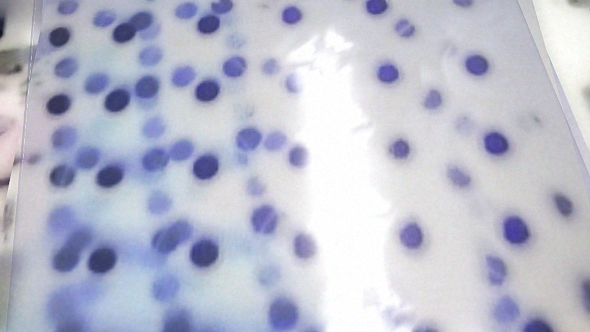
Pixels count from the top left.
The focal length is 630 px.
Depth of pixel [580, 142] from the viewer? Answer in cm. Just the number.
32.2
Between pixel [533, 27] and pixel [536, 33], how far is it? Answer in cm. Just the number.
0.4
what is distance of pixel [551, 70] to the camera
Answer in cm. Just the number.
34.1
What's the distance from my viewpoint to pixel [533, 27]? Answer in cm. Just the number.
35.5
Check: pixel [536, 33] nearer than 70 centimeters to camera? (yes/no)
yes
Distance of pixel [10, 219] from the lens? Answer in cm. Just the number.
31.9
